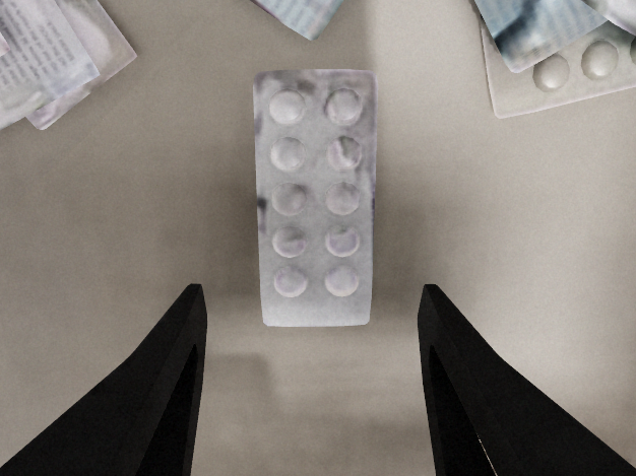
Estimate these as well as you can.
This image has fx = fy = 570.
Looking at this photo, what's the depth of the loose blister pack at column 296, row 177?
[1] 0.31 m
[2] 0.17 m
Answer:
[2]
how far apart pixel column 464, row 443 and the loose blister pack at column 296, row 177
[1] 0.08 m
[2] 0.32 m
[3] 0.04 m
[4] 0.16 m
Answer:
[1]
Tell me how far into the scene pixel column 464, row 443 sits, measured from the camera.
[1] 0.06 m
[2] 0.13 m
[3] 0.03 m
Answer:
[2]
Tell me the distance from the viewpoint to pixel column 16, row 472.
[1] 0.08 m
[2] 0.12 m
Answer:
[1]
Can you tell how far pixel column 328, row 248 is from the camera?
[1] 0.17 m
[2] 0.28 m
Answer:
[1]
